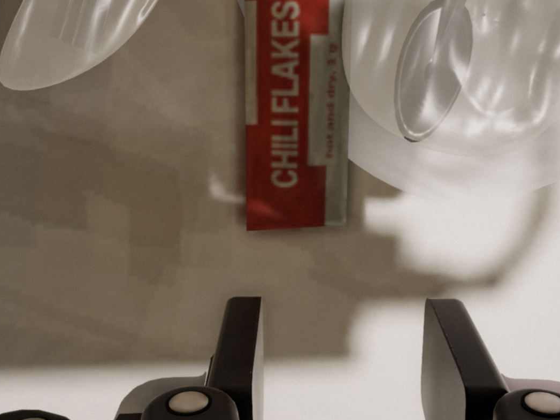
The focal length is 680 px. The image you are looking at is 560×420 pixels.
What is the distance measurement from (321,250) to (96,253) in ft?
0.18

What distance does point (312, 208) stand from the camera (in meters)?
0.17

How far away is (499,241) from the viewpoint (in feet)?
0.56

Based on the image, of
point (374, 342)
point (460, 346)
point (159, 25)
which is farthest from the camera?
point (374, 342)

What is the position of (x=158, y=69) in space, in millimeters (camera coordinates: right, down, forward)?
(-28, -33, 160)

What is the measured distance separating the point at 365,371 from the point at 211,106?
3.13 inches

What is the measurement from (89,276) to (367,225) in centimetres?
7.1

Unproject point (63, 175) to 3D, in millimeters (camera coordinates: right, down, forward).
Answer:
(-52, -8, 167)

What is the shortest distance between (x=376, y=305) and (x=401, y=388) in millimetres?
25

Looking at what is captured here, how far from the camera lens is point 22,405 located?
7.22 inches

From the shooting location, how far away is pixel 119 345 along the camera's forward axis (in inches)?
7.04

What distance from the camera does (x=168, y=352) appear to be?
0.18 m

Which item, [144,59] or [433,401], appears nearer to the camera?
[433,401]

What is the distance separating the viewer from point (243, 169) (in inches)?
6.56

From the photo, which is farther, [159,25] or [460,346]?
[159,25]

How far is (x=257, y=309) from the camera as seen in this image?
12.1 centimetres

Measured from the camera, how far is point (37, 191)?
168 mm
